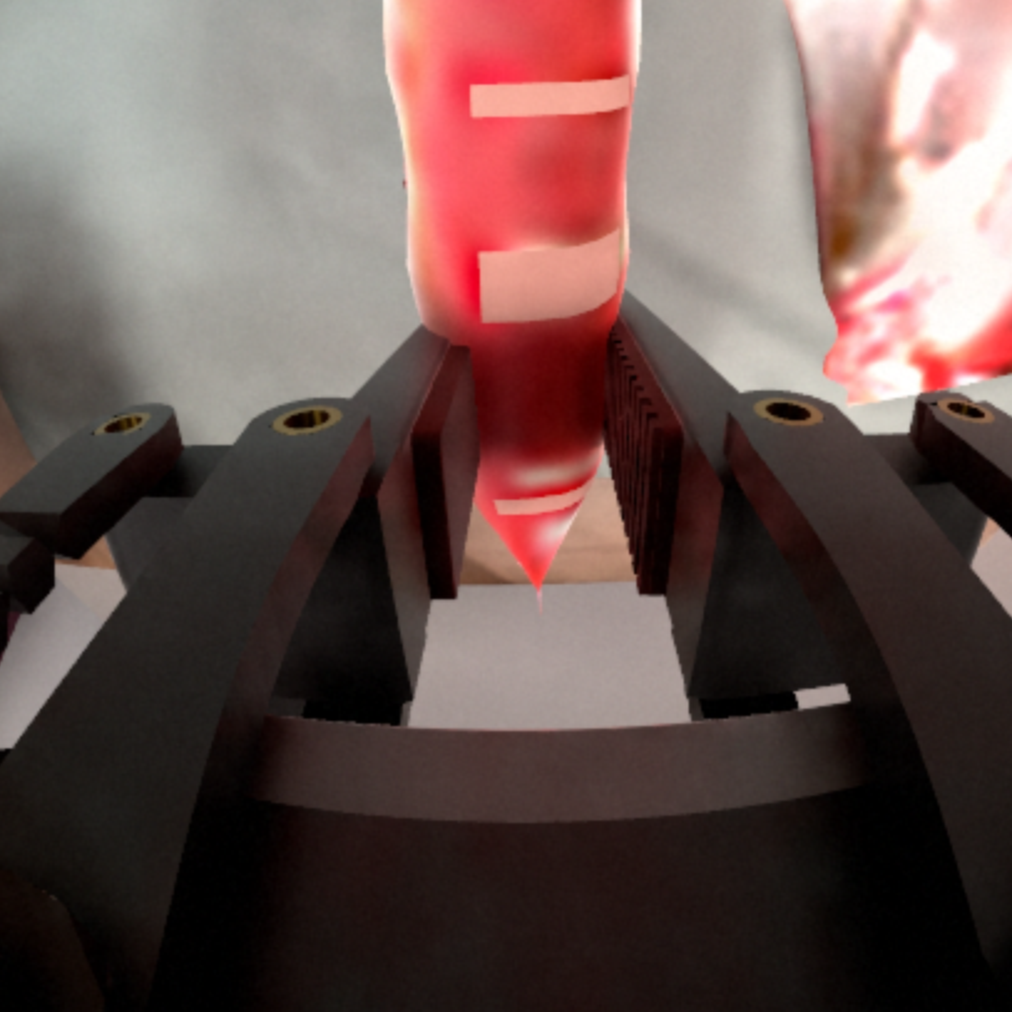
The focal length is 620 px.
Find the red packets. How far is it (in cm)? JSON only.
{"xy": [483, 58], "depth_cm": 6.0}
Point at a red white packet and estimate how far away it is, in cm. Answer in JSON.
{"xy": [943, 147], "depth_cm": 15.3}
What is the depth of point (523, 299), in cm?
8.3
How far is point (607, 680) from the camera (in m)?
1.64
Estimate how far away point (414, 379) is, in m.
0.07
